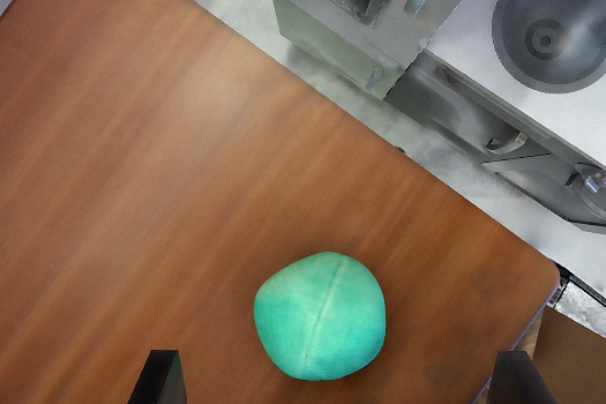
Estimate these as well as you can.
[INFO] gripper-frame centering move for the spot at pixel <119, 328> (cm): 11.5 to the left / 7.4 down
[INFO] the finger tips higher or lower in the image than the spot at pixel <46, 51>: lower
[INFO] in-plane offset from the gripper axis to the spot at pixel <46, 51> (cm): 15.6 to the left / 6.5 up
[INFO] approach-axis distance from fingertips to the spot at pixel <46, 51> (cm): 14.7
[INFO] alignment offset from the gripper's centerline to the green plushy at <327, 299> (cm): 0.1 to the left / 2.2 down
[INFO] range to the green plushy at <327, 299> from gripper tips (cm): 4.8
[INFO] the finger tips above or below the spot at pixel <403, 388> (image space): above
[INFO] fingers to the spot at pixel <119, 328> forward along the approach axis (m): 0.080
